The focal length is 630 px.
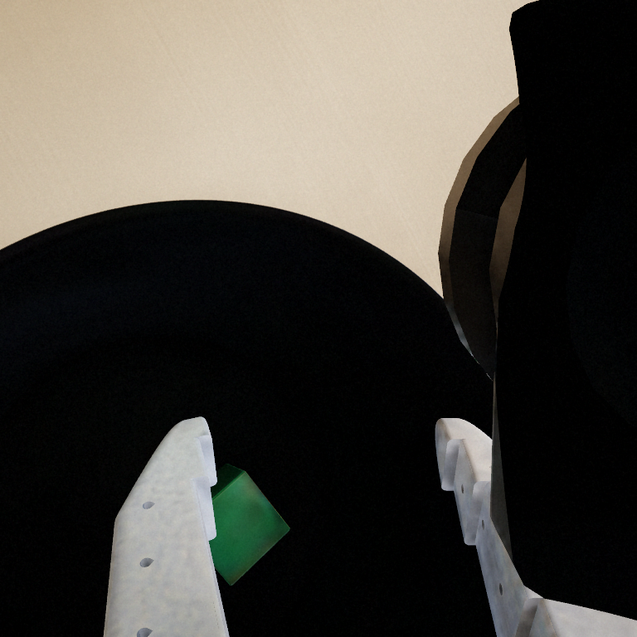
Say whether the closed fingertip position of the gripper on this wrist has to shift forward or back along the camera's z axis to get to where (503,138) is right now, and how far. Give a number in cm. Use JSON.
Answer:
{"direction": "back", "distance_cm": 9.2}

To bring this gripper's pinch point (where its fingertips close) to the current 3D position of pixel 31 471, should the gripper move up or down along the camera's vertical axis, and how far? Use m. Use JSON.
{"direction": "down", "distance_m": 0.020}

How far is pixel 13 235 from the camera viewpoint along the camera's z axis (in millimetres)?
173

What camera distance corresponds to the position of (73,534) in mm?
164

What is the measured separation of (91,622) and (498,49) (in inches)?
9.33

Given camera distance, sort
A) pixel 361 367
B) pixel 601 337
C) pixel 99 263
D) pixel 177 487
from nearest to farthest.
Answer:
pixel 601 337 < pixel 177 487 < pixel 99 263 < pixel 361 367

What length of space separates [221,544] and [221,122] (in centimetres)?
12.5

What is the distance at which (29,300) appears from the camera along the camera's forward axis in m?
0.114

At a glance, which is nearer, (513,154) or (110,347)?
(513,154)

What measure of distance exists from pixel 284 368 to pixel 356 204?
66 millimetres

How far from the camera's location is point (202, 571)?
0.258ft

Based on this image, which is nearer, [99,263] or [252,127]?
[99,263]

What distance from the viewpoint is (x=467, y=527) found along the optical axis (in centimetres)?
9.9

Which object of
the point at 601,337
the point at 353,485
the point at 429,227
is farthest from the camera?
the point at 429,227

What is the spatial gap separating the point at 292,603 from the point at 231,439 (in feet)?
0.166

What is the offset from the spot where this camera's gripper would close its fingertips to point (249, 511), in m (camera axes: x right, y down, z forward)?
(-0.023, 0.030, 0.047)

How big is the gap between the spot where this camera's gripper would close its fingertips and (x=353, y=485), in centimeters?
7.0

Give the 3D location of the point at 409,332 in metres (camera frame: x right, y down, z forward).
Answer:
(0.019, 0.003, 0.134)

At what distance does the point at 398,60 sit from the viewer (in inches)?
8.92

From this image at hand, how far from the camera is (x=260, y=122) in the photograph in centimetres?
20.4

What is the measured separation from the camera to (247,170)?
201mm

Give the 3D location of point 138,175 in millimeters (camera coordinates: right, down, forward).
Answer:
(-53, -43, 188)

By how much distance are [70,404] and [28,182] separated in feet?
0.208

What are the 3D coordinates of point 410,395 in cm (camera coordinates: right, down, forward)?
(2.1, 1.8, 14.8)

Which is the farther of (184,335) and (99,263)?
(184,335)

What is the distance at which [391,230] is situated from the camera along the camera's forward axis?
218mm

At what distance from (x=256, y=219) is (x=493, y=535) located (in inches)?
2.53
